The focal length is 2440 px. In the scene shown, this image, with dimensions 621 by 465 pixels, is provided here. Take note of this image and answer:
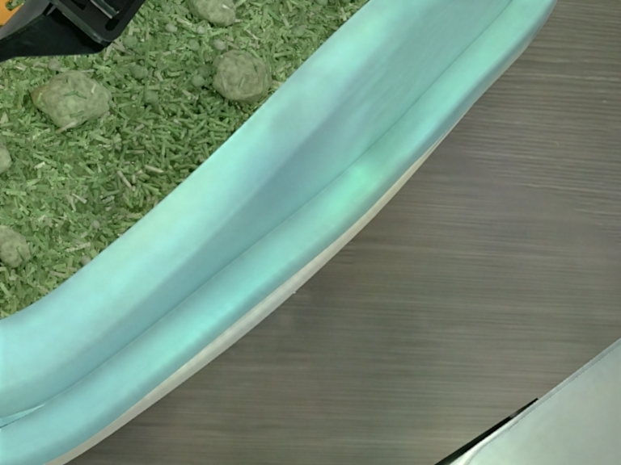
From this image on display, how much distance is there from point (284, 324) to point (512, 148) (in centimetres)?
16.7

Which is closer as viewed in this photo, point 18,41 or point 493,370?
point 18,41

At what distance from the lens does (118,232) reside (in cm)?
101.7

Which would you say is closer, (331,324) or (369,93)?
(369,93)

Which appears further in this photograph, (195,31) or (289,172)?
(195,31)

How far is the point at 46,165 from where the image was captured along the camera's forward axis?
1020mm

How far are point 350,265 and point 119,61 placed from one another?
0.442 feet

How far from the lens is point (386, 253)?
42.52 inches

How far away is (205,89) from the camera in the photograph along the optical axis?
1.077 m

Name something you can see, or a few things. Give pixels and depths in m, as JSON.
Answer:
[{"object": "litter box", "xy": [230, 334], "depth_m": 0.912}]

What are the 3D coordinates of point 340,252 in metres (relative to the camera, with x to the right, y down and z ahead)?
(0.013, 0.009, 1.072)

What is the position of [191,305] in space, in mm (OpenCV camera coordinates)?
(-44, 27, 901)

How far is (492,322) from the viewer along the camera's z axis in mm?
1079

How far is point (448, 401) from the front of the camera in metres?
1.046

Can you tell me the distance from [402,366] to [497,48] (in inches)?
5.61

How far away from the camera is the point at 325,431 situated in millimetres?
1015

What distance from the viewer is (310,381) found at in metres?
1.027

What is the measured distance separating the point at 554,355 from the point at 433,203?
0.089 metres
